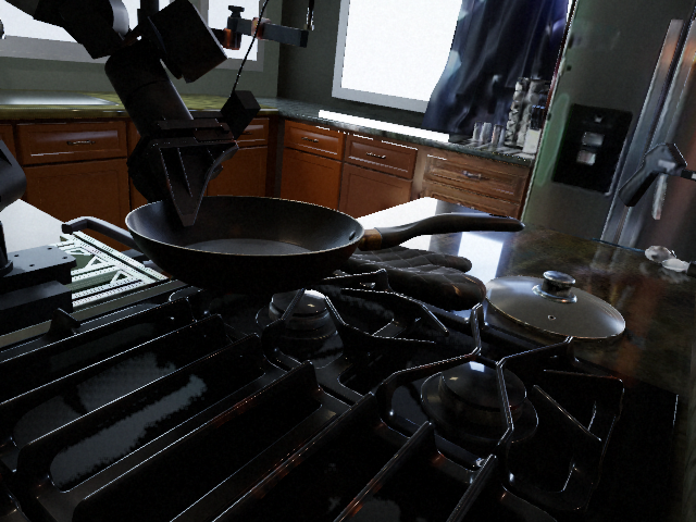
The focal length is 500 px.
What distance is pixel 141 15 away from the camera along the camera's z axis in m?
0.846

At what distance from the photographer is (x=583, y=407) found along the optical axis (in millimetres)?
499

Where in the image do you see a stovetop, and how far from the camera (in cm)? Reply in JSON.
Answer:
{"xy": [548, 501], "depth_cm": 34.4}

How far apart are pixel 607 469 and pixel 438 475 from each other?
0.164 metres

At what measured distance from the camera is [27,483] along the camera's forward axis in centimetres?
30.6

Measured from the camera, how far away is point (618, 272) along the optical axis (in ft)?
2.955

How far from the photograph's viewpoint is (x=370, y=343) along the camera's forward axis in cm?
47.4

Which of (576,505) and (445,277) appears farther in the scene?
(445,277)

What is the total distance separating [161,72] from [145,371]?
1.010ft

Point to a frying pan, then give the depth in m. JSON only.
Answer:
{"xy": [261, 230], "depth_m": 0.520}

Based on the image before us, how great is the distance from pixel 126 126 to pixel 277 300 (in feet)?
6.449

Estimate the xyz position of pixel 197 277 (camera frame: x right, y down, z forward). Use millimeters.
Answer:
(-110, 12, 363)

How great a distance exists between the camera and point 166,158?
489mm

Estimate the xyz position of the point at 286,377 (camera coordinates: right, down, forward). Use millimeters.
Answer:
(-50, 94, 400)

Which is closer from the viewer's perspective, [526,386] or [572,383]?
[572,383]

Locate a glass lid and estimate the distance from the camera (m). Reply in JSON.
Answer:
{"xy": [544, 315], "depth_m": 0.653}

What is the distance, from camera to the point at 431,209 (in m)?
1.161

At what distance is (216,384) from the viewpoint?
1.541ft

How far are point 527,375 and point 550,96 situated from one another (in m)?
1.836

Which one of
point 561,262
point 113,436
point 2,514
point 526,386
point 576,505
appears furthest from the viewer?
point 561,262
